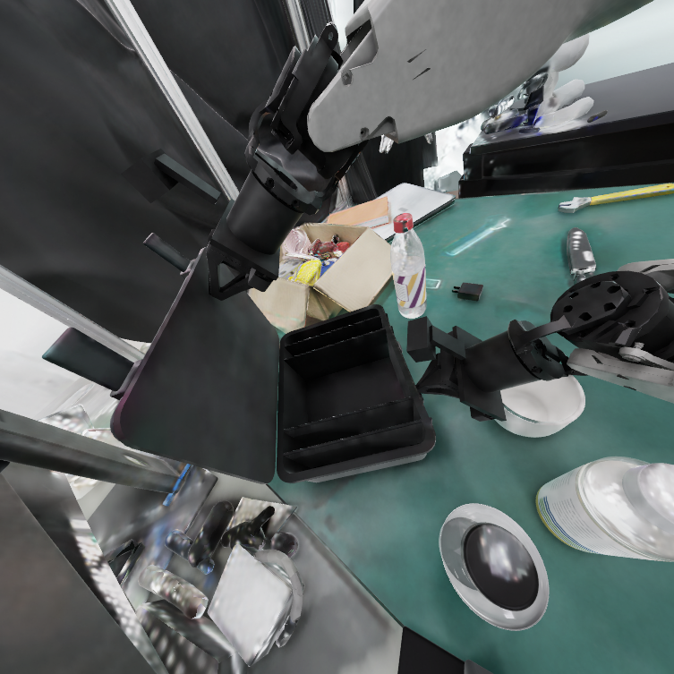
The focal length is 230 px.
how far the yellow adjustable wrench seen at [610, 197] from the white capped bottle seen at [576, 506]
Straight line: 74 centimeters.

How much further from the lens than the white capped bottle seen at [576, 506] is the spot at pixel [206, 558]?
14 centimeters behind.

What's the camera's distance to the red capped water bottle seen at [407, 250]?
Roughly 40 centimeters.

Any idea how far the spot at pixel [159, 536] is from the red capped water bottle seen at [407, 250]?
roughly 66 centimeters

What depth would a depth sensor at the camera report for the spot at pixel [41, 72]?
39 centimeters.

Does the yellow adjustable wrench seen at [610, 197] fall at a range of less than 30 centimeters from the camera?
no

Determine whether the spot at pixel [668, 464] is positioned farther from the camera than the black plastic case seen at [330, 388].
no

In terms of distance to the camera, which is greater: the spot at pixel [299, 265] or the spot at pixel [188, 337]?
The spot at pixel [299, 265], by depth.

